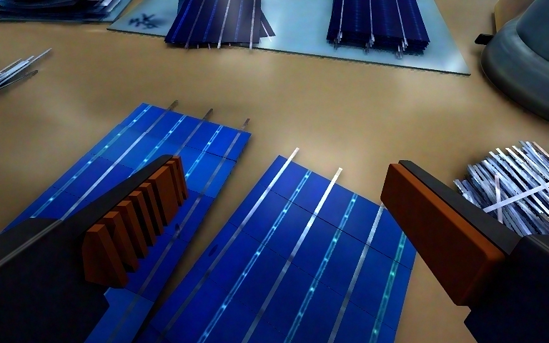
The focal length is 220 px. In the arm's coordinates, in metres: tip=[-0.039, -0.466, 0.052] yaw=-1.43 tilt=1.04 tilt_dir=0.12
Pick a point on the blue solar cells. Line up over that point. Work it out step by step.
Blue solar cells: at (395, 43)
Where the gripper would land: (277, 237)
Error right in the image: about 0.131 m
Error up in the image: about 0.227 m
Image right, in the arm's axes = (cos(yaw), sin(yaw)) = (cos(-1.43), sin(-1.43)) = (0.140, -0.990)
Image up, in the arm's axes = (-sin(yaw), cos(yaw)) = (0.990, 0.140)
Move = error right * image right + error up * image up = 0.131 * (0.140, -0.990) + 0.227 * (0.990, 0.140) = (0.243, -0.098) m
Target = tip + move = (-0.039, -0.466) + (0.243, -0.098) = (0.204, -0.564) m
Length of the move = sqrt(0.243^2 + (-0.098)^2) = 0.262 m
Already lined up (within 0.02 m)? 0.262 >= 0.02, so no
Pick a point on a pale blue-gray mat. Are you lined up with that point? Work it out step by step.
Pale blue-gray mat: at (300, 21)
Where the gripper would land: (277, 237)
Error right in the image: about 0.023 m
Error up in the image: about 0.291 m
Image right, in the arm's axes = (cos(yaw), sin(yaw)) = (cos(-1.43), sin(-1.43)) = (0.140, -0.990)
Image up, in the arm's axes = (-sin(yaw), cos(yaw)) = (0.990, 0.140)
Move = error right * image right + error up * image up = 0.023 * (0.140, -0.990) + 0.291 * (0.990, 0.140) = (0.291, 0.018) m
Target = tip + move = (-0.039, -0.466) + (0.291, 0.018) = (0.252, -0.448) m
Length of the move = sqrt(0.291^2 + 0.018^2) = 0.292 m
Lined up (within 0.02 m)? 0.292 >= 0.02, so no
